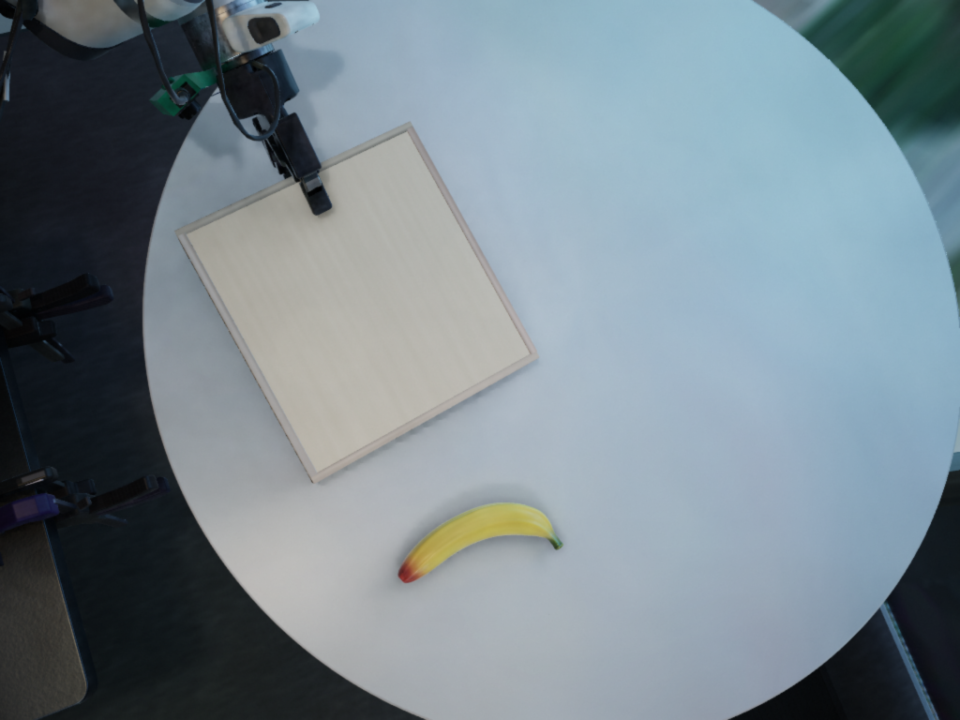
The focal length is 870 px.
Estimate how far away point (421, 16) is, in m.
1.106
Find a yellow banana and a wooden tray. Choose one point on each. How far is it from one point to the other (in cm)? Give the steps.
Yellow banana: at (466, 526), depth ≈ 93.7 cm
Wooden tray: at (348, 318), depth ≈ 93.2 cm
Offset across the image ≈ 25.6 cm
Depth offset = 93.7 - 93.2 = 0.5 cm
Distance = sqrt(offset across the image^2 + depth offset^2) = sqrt(25.6^2 + 0.5^2) = 25.6 cm
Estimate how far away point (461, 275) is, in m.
0.964
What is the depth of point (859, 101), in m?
1.177
